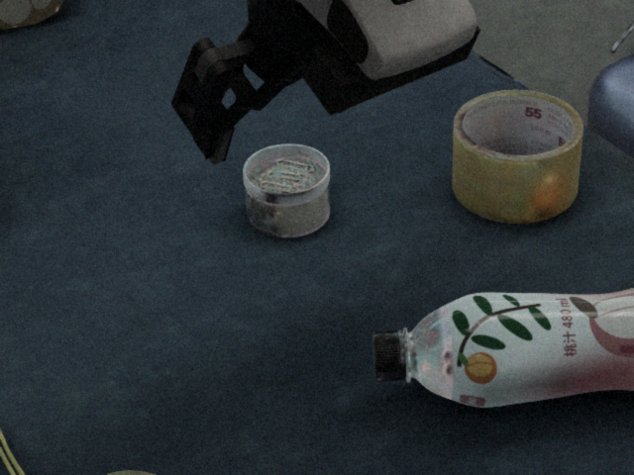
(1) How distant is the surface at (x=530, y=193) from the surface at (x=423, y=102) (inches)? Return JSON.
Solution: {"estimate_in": 6.9}
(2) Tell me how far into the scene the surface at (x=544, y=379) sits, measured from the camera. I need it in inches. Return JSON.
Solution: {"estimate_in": 33.9}
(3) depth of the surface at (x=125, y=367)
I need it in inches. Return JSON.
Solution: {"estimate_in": 36.8}
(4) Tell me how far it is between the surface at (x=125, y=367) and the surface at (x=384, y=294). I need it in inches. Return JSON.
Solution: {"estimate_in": 7.0}
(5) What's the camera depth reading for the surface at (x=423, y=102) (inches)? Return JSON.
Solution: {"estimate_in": 45.8}
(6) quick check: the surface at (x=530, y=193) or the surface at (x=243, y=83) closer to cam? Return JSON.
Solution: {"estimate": "surface at (x=243, y=83)"}
